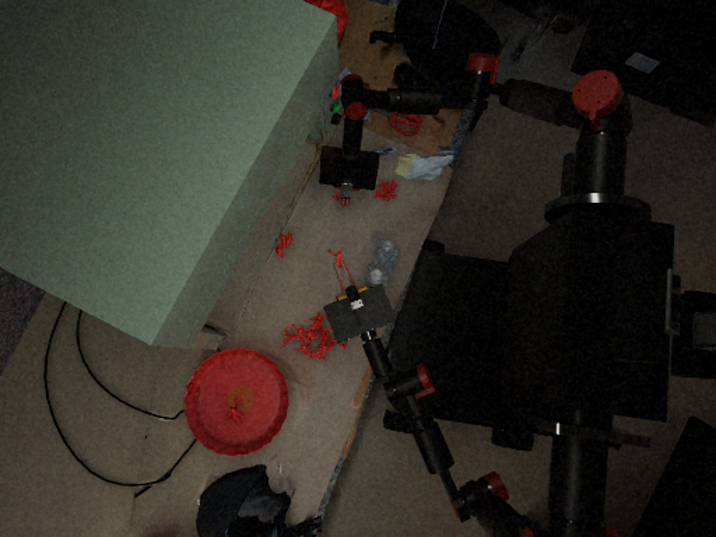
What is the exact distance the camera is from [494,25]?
89.50 inches

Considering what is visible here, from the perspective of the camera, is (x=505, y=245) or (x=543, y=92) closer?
(x=543, y=92)

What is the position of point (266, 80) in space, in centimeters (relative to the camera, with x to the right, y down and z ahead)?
(-17.2, -35.3, 96.4)

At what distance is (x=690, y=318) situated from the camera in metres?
0.82

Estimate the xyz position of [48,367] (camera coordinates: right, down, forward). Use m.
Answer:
(-0.778, 0.248, 1.290)

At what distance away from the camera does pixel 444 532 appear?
190.9 centimetres

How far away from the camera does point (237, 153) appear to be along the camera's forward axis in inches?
36.94

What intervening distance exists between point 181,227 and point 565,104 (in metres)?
0.76

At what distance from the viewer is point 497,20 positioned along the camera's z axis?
2.28 m

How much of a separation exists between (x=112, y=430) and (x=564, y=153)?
1947mm

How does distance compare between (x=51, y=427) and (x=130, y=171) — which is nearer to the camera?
(x=130, y=171)

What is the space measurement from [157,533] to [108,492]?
0.15 m

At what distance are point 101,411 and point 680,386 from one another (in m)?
2.04

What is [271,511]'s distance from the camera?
119.8 centimetres

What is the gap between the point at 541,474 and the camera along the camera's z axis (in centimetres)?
194.7

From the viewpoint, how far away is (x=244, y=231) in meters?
1.07

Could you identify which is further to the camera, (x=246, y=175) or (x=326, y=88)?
(x=326, y=88)
